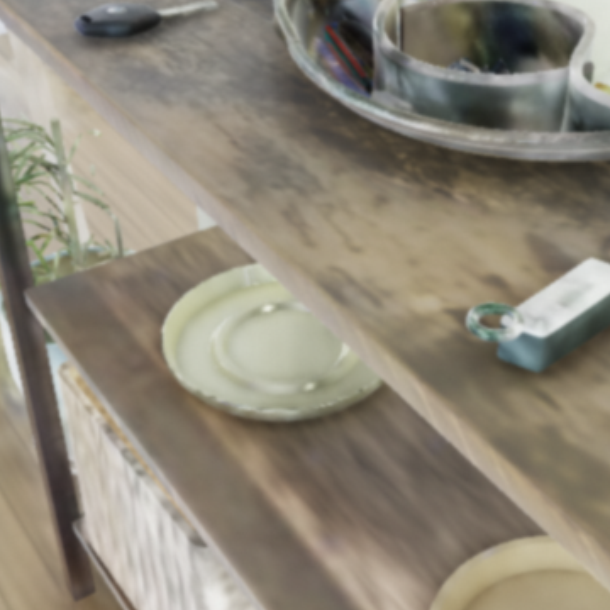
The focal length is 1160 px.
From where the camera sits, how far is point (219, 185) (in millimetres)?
539

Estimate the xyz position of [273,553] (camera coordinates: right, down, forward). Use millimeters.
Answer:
(-21, 170, 795)

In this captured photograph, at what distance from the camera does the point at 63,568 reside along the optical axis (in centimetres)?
128.9

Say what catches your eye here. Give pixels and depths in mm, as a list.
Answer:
- potted plant (90, 258): 1458 mm
- small rectangular block (566, 312): 418 mm

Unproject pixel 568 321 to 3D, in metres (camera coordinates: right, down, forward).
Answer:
(0.096, 0.006, 0.417)

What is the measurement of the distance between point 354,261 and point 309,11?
203 mm

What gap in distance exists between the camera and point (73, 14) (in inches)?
27.86

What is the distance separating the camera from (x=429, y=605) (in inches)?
29.70

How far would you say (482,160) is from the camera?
1.815 ft

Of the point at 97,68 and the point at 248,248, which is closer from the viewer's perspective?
the point at 248,248

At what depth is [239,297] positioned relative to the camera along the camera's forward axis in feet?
3.38

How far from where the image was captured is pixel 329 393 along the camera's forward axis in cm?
92.2

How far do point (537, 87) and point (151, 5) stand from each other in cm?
29.2

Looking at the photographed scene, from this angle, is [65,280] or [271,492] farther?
[65,280]

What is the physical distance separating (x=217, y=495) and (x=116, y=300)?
26.4 cm

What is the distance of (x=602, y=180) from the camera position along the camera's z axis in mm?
535

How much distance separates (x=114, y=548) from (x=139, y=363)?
0.25 m
